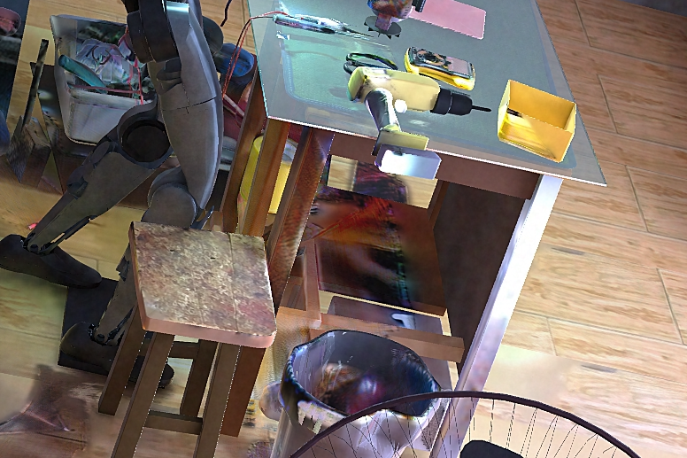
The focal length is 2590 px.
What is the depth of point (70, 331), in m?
4.56
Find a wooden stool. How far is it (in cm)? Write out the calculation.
Pixel: (217, 283)
Opposite edges: (176, 431), (211, 230)
Apparent span = sqrt((211 - 176)^2 + (431 - 230)^2) = 204 px
True span ≈ 35.1 cm
Depth = focal length * true span / apparent span = 2590 * 35.1 / 204 = 445.6 cm
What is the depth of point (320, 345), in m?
4.45
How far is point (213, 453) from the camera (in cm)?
427.4
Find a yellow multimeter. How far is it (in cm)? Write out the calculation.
Pixel: (466, 78)
Opposite edges: (404, 58), (474, 77)
Apparent span = sqrt((474 - 404)^2 + (77 - 58)^2) = 73 px
True span ≈ 12.3 cm
Depth = focal length * true span / apparent span = 2590 * 12.3 / 73 = 436.4 cm
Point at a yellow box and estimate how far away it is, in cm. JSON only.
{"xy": [546, 135], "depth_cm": 426.4}
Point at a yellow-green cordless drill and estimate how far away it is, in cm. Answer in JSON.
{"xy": [406, 151], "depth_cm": 411.4}
